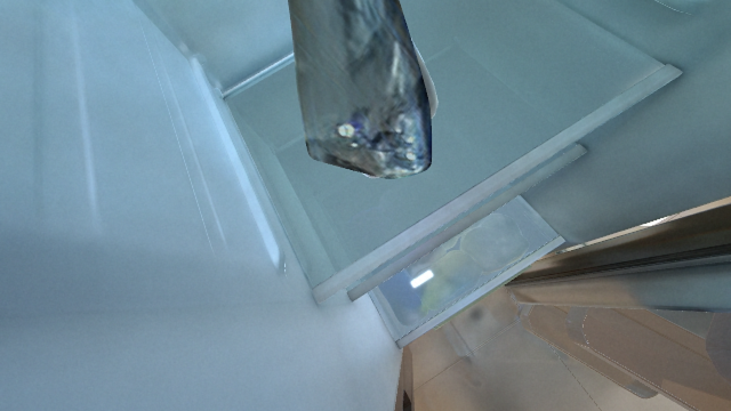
Estimate, in the real 3D scene, the distance from the plastic bags @ [363, 75] to the surface at [313, 19]. Give it in m.
0.037
From where the camera stands, is the surface at [401, 246] or the plastic bags @ [363, 75] closer?
plastic bags @ [363, 75]
Pick the nearer of the surface at [537, 151] and the surface at [305, 102].
surface at [305, 102]
The surface at [344, 22] is how far from the camera? Give it in m.
0.133
camera to the surface at [499, 186] distance pls
Give it in m.
0.251
